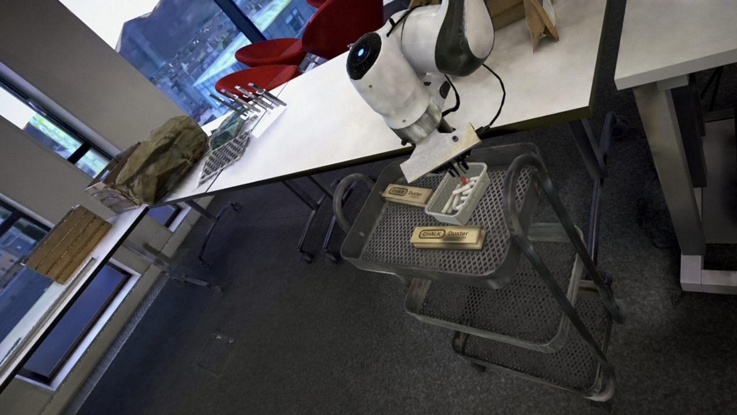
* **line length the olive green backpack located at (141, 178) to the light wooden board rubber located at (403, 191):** 152.5 cm
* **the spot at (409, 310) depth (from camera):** 102.5 cm
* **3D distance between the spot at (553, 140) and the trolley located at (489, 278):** 128.0 cm
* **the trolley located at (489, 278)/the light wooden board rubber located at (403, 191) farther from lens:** the light wooden board rubber
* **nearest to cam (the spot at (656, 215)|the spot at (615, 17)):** the spot at (656, 215)
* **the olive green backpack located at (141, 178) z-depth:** 188.5 cm
